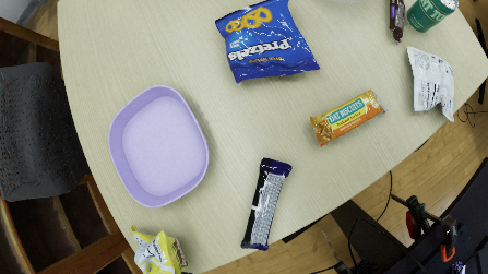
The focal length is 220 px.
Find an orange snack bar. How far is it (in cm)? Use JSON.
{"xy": [354, 111], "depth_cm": 29.2}
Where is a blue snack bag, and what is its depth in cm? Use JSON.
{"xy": [246, 35], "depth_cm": 29.0}
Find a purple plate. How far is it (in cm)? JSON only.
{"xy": [165, 137], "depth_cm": 33.9}
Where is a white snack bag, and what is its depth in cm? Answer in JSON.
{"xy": [429, 73], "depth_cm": 27.6}
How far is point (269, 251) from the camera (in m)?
1.028
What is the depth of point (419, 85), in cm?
28.2
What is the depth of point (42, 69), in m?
0.443
